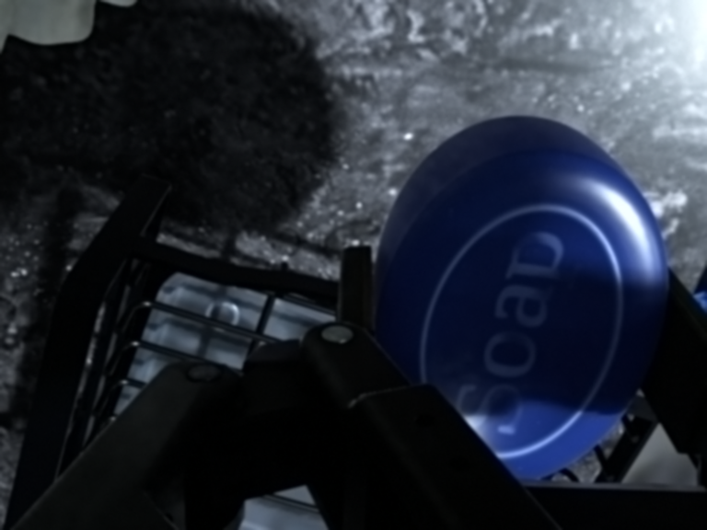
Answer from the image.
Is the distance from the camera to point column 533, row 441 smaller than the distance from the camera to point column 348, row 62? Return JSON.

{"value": true}

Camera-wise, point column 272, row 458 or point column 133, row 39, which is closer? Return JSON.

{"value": "point column 272, row 458"}

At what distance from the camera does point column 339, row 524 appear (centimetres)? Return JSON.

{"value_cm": 11.9}

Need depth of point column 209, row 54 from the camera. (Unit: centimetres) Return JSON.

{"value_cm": 25.1}

